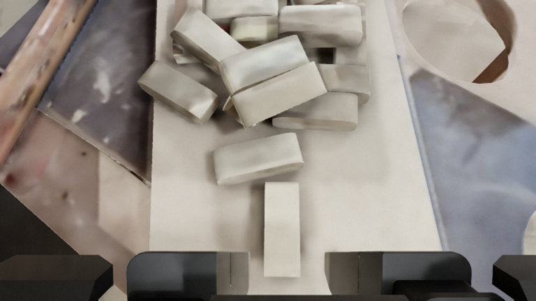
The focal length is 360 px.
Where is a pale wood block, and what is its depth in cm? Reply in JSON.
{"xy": [289, 238], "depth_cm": 23.2}
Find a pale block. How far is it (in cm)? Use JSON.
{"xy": [337, 27], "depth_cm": 26.0}
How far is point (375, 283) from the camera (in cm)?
12.1
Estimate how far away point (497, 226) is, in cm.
26.4
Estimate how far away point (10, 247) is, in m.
0.420
